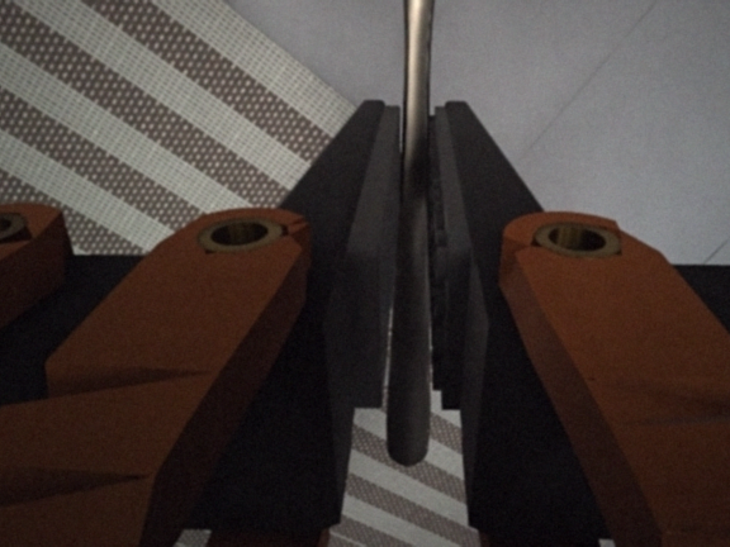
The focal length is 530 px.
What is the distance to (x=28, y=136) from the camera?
0.540 feet

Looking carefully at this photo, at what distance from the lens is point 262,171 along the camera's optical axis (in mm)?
174

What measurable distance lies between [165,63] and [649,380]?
6.53 inches

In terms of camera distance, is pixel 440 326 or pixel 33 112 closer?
pixel 440 326

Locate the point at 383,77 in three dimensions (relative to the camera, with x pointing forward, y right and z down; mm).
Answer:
(166, 6, -62)

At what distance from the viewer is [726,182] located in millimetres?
190

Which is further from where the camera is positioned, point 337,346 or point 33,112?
point 33,112

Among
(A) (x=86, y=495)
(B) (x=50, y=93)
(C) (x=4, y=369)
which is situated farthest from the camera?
(B) (x=50, y=93)

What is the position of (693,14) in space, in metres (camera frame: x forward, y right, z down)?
(0.164, 0.107, -0.085)

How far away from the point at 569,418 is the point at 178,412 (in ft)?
0.061

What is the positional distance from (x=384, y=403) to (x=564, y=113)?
13.0 centimetres

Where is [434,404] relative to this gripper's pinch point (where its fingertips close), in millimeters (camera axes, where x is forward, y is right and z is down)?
(114, 19, 78)

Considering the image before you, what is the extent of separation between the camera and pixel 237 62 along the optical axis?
0.524 feet

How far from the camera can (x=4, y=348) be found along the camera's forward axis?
3.9 cm

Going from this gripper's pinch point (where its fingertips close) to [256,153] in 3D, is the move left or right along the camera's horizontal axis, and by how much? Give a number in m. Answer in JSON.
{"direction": "left", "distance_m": 0.044}

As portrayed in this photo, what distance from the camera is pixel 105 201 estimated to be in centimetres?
17.4

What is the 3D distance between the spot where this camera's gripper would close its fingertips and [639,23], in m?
0.114

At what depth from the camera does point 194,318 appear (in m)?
0.030

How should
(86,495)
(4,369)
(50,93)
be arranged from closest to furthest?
(86,495) < (4,369) < (50,93)

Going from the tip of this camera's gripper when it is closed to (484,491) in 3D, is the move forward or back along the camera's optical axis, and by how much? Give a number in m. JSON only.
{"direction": "back", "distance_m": 0.062}

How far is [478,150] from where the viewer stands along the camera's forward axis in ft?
0.237

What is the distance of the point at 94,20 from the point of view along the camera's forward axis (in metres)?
0.153

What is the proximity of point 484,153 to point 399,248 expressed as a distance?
0.046m

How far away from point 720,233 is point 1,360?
0.759 feet

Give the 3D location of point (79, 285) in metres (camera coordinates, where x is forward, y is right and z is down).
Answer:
(0.043, -0.022, 0.001)

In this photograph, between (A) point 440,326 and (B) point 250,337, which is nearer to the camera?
(B) point 250,337
